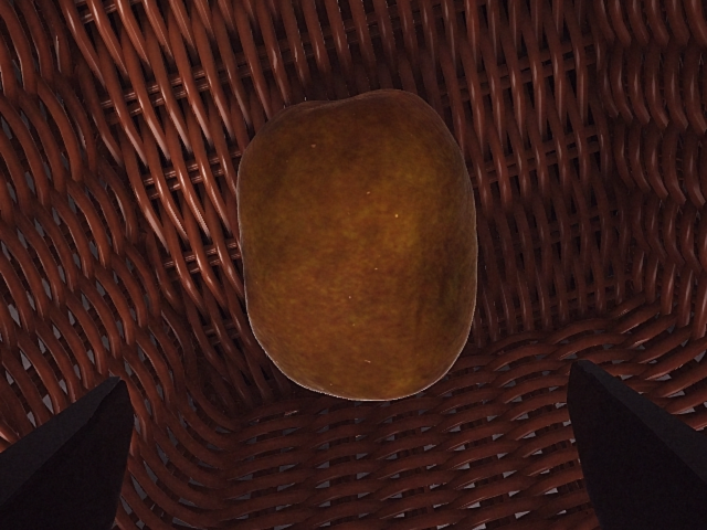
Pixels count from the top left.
Q: For this image, determine the depth of the spot at pixel [407, 525]. In millimeters, please. Digits only.
A: 185
Q: What's the length of the vector from the yellowish brown fruit located at [307, 191] to the spot at pixel [460, 479] in millimeters? Digits only.
A: 88
Q: the spot at pixel [362, 89] or the yellowish brown fruit located at [307, 191] nearer to camera
A: yellowish brown fruit located at [307, 191]
Q: Okay, the spot at pixel [381, 451] versus the spot at pixel [702, 74]: which one's closer to the camera?
A: spot at pixel [702, 74]
